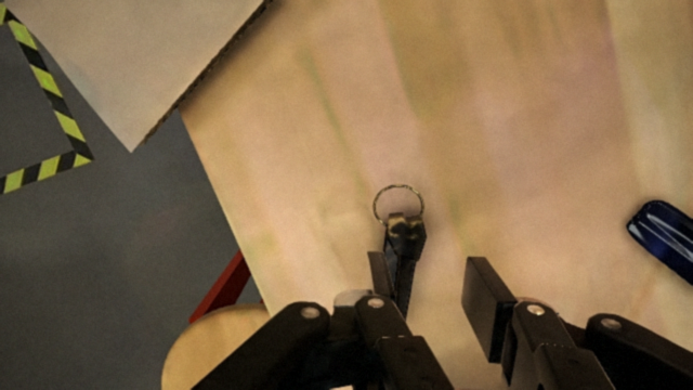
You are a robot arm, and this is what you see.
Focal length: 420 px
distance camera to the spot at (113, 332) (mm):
1463
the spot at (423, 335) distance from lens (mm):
205
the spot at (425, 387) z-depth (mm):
80
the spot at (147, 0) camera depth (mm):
163
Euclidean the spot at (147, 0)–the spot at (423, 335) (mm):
189
